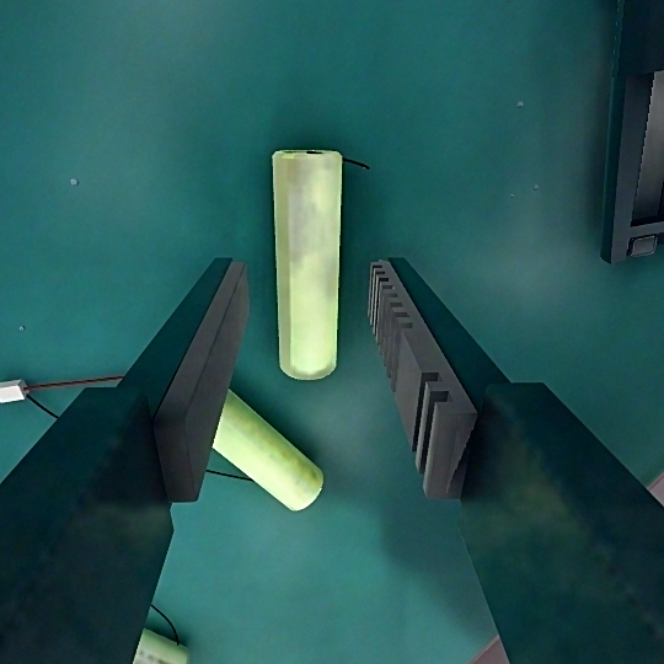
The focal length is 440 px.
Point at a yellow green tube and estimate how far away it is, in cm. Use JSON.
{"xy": [294, 186], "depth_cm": 8.8}
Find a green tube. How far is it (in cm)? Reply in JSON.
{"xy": [155, 649], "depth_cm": 16.7}
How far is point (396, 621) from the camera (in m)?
0.18
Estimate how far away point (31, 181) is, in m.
0.10
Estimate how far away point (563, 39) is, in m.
0.09
